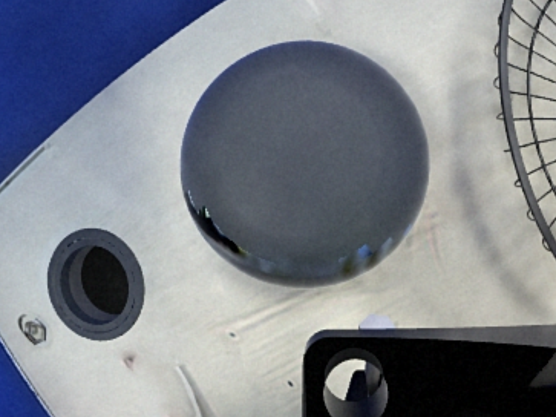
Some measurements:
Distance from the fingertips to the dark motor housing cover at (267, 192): 7 cm.
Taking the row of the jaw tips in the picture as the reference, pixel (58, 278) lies above it.
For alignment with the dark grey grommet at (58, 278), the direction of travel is left.
